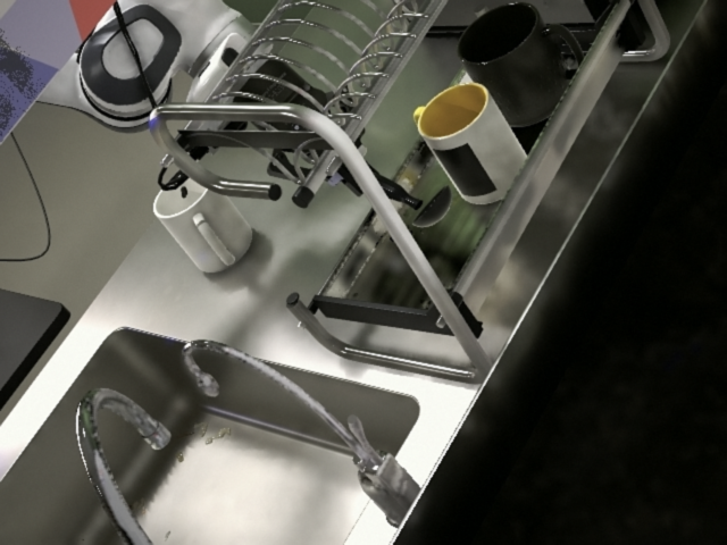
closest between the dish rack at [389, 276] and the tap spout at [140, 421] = tap spout
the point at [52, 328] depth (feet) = 5.7
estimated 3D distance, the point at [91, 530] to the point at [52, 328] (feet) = 0.9
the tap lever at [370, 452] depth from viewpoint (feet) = 3.8
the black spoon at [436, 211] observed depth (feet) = 4.4
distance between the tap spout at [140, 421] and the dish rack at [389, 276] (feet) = 1.1
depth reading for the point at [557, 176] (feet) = 4.8
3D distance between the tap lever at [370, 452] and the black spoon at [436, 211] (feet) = 0.9
